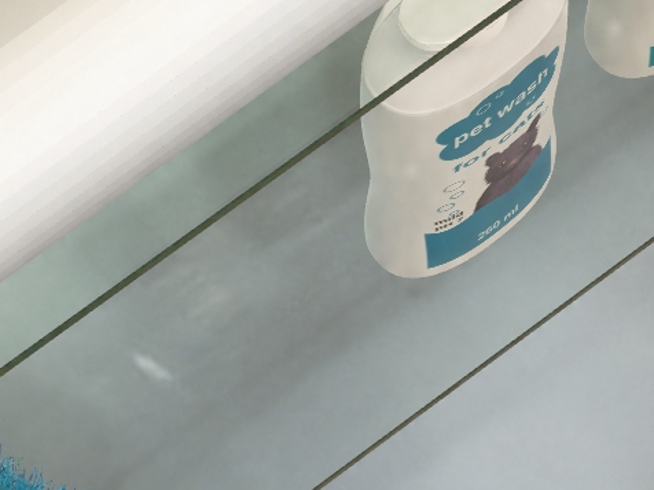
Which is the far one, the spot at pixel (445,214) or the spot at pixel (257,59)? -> Of the two, the spot at pixel (445,214) and the spot at pixel (257,59), the farther is the spot at pixel (445,214).
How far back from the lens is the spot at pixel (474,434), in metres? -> From the viewpoint of this photo, the spot at pixel (474,434) is 1.71 metres away.
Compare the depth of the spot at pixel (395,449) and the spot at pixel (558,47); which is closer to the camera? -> The nearer to the camera, of the spot at pixel (395,449) and the spot at pixel (558,47), is the spot at pixel (558,47).
